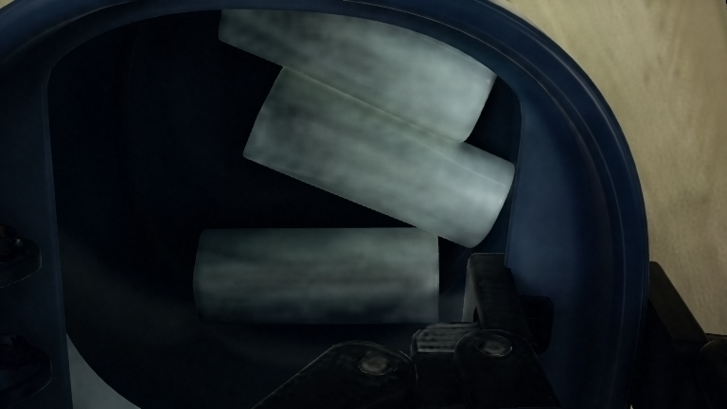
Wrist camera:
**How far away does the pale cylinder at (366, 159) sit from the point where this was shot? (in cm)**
25.0

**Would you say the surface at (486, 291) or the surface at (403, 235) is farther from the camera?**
surface at (403, 235)

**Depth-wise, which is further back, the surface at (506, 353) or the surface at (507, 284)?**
surface at (507, 284)

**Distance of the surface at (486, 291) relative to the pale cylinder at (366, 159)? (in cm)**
10.5

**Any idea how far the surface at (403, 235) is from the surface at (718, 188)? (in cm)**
11.2

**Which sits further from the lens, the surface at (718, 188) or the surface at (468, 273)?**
surface at (718, 188)

